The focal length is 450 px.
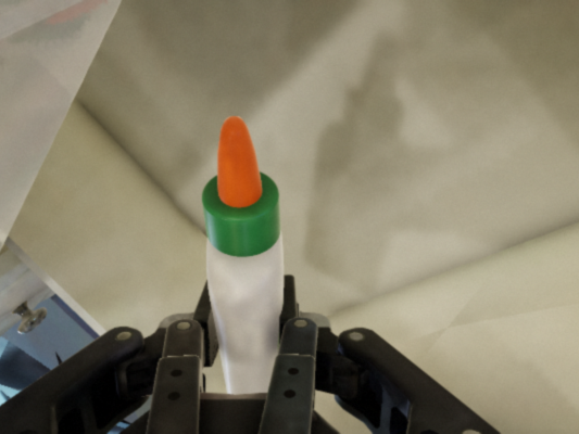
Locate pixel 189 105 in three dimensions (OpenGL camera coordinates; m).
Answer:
(-0.059, 0.065, -0.262)

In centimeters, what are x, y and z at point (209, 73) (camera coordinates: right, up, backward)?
(-4.4, 7.8, -24.3)

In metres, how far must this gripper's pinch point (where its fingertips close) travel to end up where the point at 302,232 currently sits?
0.086

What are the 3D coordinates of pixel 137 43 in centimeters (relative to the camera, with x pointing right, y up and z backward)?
(-8.6, 9.8, -25.4)

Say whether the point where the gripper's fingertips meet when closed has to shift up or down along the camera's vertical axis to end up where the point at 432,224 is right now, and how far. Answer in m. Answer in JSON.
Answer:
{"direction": "up", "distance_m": 0.032}

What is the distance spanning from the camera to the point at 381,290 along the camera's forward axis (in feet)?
0.908

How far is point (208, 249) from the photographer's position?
15.5 cm

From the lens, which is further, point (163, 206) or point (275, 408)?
point (163, 206)

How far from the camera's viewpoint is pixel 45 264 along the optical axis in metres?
0.248

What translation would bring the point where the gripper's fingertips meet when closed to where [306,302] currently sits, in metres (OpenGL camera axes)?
(0.030, -0.024, -0.114)

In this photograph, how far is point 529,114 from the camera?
0.610 feet

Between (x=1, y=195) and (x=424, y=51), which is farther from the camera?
(x=424, y=51)

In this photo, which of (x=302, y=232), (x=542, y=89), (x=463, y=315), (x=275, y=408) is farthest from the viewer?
(x=302, y=232)

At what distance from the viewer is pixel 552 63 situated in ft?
0.567

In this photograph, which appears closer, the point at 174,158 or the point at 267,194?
the point at 267,194

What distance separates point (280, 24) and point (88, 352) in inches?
6.35

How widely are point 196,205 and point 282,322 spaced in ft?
0.545

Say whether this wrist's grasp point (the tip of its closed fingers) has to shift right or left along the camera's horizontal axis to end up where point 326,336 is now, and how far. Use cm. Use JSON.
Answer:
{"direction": "right", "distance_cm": 3.1}

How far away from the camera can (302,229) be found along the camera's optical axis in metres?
0.278

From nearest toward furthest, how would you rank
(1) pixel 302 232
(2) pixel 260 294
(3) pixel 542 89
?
(2) pixel 260 294, (3) pixel 542 89, (1) pixel 302 232

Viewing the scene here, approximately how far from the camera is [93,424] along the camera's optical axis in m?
0.135

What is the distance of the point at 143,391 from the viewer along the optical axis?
0.490 feet

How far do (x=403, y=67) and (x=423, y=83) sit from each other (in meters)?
0.011

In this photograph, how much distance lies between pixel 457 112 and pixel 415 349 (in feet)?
0.359

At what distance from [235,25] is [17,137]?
0.506ft

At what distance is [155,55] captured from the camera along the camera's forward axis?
25.3 cm

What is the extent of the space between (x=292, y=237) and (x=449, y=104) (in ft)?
0.414
